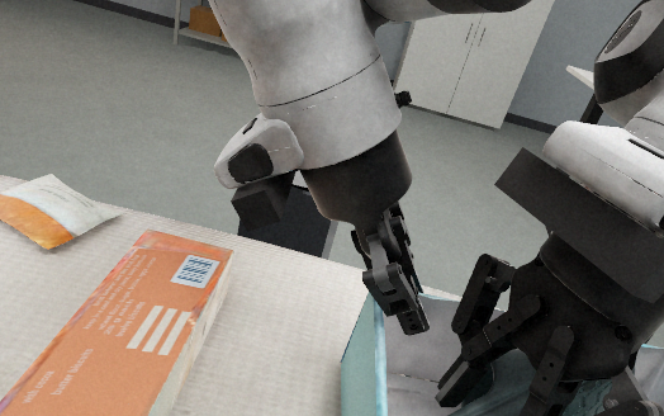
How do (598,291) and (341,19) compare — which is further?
(341,19)

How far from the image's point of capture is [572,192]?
227 millimetres

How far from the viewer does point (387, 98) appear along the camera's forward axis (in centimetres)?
30.6

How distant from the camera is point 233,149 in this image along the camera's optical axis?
1.048 ft

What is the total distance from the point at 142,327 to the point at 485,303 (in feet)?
0.823

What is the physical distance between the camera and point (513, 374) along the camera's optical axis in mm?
338

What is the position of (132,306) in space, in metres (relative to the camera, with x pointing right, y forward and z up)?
(-0.154, 0.380, -0.076)

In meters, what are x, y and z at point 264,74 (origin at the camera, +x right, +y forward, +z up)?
(-0.040, 0.290, 0.080)

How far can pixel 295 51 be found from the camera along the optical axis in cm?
27.5

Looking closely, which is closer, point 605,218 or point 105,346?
point 605,218

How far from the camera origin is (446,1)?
0.266m

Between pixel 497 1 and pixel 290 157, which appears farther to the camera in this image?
pixel 290 157

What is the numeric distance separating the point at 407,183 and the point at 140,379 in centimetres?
22.3

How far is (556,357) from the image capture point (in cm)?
27.1

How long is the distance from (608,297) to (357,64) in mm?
188

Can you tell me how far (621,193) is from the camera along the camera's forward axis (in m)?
0.201

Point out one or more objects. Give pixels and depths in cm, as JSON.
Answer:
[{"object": "orange box", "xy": [77, 410], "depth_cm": 30.0}]

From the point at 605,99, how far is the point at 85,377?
394mm
